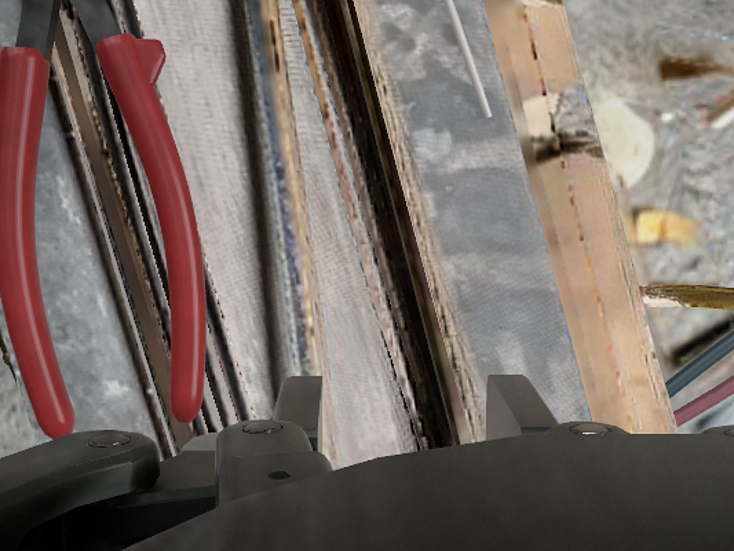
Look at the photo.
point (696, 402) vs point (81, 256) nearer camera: Point (81, 256).
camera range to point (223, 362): 298 mm.
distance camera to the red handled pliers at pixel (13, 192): 282 mm.
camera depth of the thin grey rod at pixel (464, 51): 298 mm.
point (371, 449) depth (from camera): 297 mm.
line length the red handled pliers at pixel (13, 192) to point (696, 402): 730 mm.
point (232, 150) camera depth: 292 mm.
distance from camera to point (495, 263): 305 mm.
